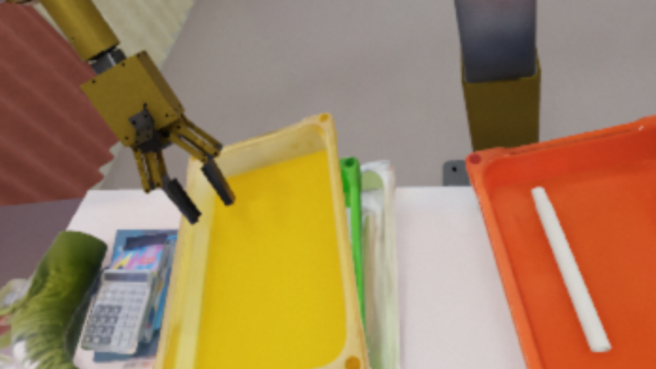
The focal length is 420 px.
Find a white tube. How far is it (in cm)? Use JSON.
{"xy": [577, 294], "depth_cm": 55.1}
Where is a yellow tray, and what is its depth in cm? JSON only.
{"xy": [232, 279], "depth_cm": 72.3}
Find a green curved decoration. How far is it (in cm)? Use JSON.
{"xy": [38, 317], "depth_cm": 89.6}
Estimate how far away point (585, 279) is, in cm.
57.8
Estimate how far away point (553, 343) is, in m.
0.55
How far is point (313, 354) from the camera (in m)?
0.60
